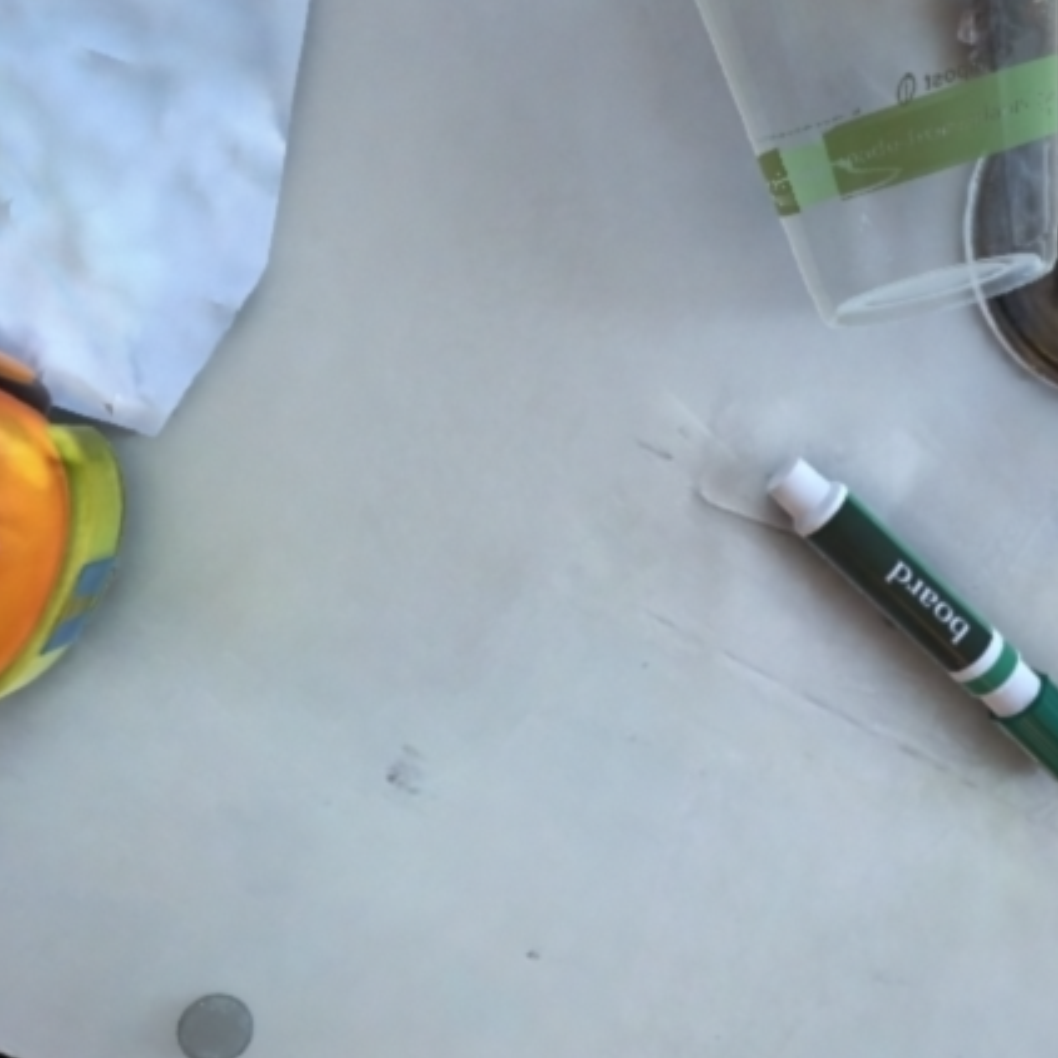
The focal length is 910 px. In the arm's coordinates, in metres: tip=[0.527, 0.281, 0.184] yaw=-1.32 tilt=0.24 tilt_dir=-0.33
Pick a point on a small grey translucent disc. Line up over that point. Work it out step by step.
Small grey translucent disc: pixel (211, 1039)
Spot straight below the gripper: (548, 645)
Error right in the picture ≈ -0.088 m
Error up in the picture ≈ -0.099 m
Picture right, in the arm's axes = (cos(yaw), sin(yaw)) = (cos(-1.32), sin(-1.32)) = (0.248, -0.969)
Picture up, in the arm's axes = (-sin(yaw), cos(yaw)) = (0.969, 0.248)
Move = error right * picture right + error up * picture up = -0.088 * (0.248, -0.969) + (-0.099) * (0.969, 0.248) = (-0.118, 0.061) m
Target = tip + move = (0.527, 0.281) + (-0.118, 0.061) = (0.409, 0.342) m
Distance to move = sqrt((-0.118)^2 + 0.061^2) = 0.133 m
Lined up to begin with (within 0.02 m)? 0.133 >= 0.02, so no
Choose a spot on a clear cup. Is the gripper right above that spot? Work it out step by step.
Clear cup: pixel (886, 63)
Spot straight below the gripper: (548, 645)
Error right in the picture ≈ 0.062 m
Error up in the picture ≈ 0.126 m
Picture right, in the arm's axes = (cos(yaw), sin(yaw)) = (cos(-1.32), sin(-1.32)) = (0.248, -0.969)
Picture up, in the arm's axes = (-sin(yaw), cos(yaw)) = (0.969, 0.248)
Move = error right * picture right + error up * picture up = 0.062 * (0.248, -0.969) + 0.126 * (0.969, 0.248) = (0.137, -0.029) m
Target = tip + move = (0.527, 0.281) + (0.137, -0.029) = (0.664, 0.252) m
Distance to move = sqrt(0.137^2 + (-0.029)^2) = 0.140 m
Lined up (within 0.02 m)? 0.140 >= 0.02, so no
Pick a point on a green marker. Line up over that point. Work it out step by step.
Green marker: pixel (833, 510)
Spot straight below the gripper: (548, 645)
Error right in the picture ≈ 0.072 m
Error up in the picture ≈ 0.036 m
Picture right, in the arm's axes = (cos(yaw), sin(yaw)) = (cos(-1.32), sin(-1.32)) = (0.248, -0.969)
Picture up, in the arm's axes = (-sin(yaw), cos(yaw)) = (0.969, 0.248)
Move = error right * picture right + error up * picture up = 0.072 * (0.248, -0.969) + 0.036 * (0.969, 0.248) = (0.053, -0.061) m
Target = tip + move = (0.527, 0.281) + (0.053, -0.061) = (0.580, 0.220) m
Distance to move = sqrt(0.053^2 + (-0.061)^2) = 0.081 m
Lined up to begin with (within 0.02 m)? 0.081 >= 0.02, so no
